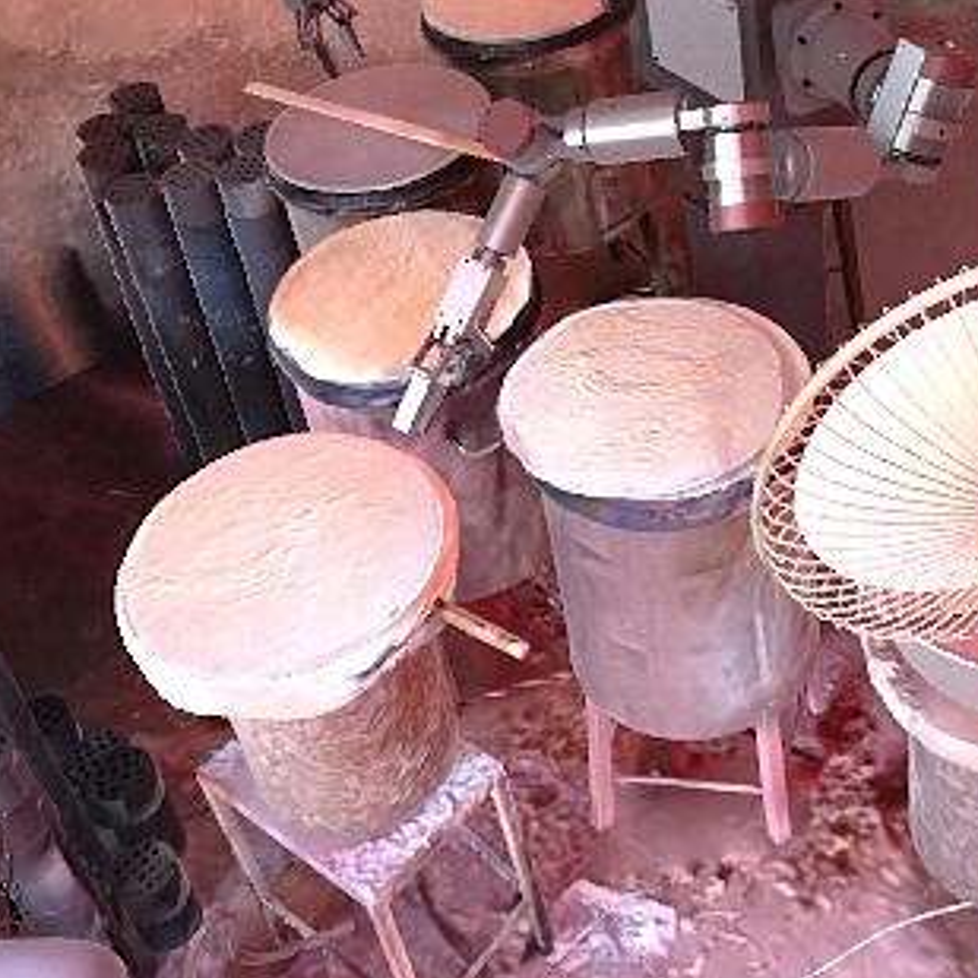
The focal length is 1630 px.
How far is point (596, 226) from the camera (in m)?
3.197
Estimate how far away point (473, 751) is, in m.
2.164
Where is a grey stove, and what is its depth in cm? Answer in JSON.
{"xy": [713, 666], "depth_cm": 221.7}
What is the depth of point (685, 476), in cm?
200.9
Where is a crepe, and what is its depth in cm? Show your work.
Pixel: (311, 574)
Edges: (133, 632), (429, 483)
Span in pixels = sqrt((429 - 133)^2 + (632 - 483)^2) = 331 px
True span: about 37.8 cm
Depth = focal length * true span / span in pixels = 1630 * 37.8 / 331 = 186.1 cm
